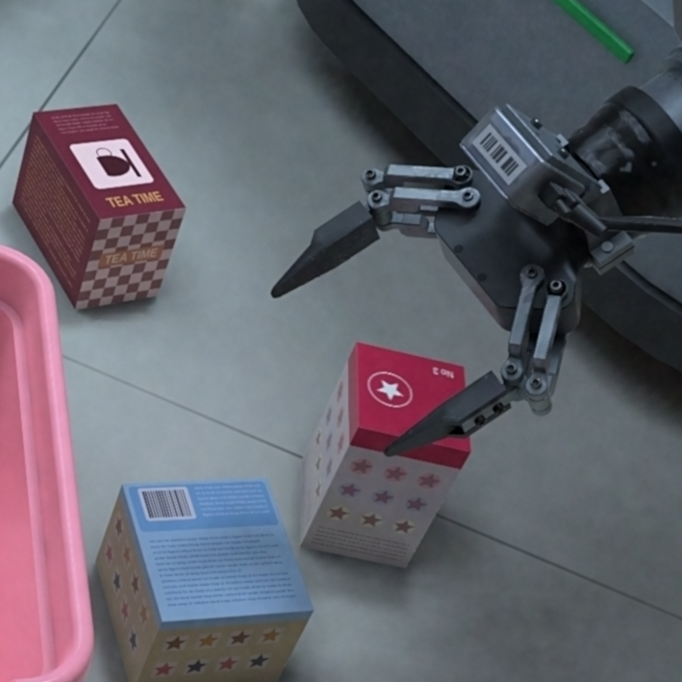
1. What's the range from the camera to the dark red box at pixel (107, 239)?
A) 41 in
B) 88 in
A
2. What's the range from the camera to the light blue box at pixel (231, 561)?
A) 142 in
B) 34 in
C) 70 in
B
3. What's the range from the camera to pixel (249, 269)?
A) 142 in
B) 26 in
C) 45 in
D) 80 in
C
4. What's the range from the camera to pixel (21, 102)?
A) 74 in
B) 47 in
C) 178 in
D) 115 in
B
5. What's the range from the camera to pixel (225, 43)?
A) 53 in
B) 83 in
C) 33 in
D) 21 in
A
6. What's the range from the camera to pixel (514, 416)?
A) 75 in
B) 45 in
C) 26 in
D) 127 in
B
7. What's the spatial distance between the light blue box at pixel (231, 561) and the dark red box at pixel (107, 239)?
A) 69 in
B) 19 in
C) 10 in
D) 36 in
C
